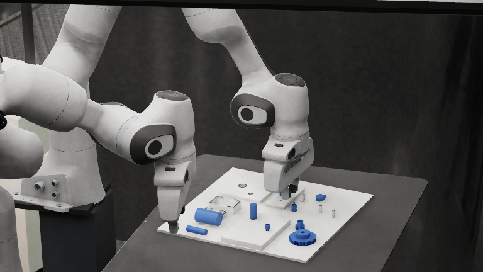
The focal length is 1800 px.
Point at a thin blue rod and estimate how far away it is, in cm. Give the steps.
Pixel: (199, 232)
Endpoints: (186, 228), (207, 232)
Apparent size = √((207 - 186)² + (232 - 228)²) = 21 px
True size ≈ 5.2 cm
Distance from the camera = focal length × true size / apparent size = 1800 × 5.2 / 21 = 445.7 cm
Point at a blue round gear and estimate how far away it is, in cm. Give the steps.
Pixel: (299, 235)
Endpoints: (289, 237), (316, 237)
Apparent size = 316 - 289 = 27 px
True size ≈ 6.2 cm
Distance from the camera = focal length × true size / apparent size = 1800 × 6.2 / 27 = 413.3 cm
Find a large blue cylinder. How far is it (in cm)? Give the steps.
Pixel: (204, 217)
Endpoints: (194, 214), (221, 219)
Apparent size = √((221 - 194)² + (219 - 214)²) = 27 px
True size ≈ 6.4 cm
Distance from the camera = focal length × true size / apparent size = 1800 × 6.4 / 27 = 426.7 cm
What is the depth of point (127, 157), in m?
3.673
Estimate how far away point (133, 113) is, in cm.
371.1
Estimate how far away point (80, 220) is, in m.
4.297
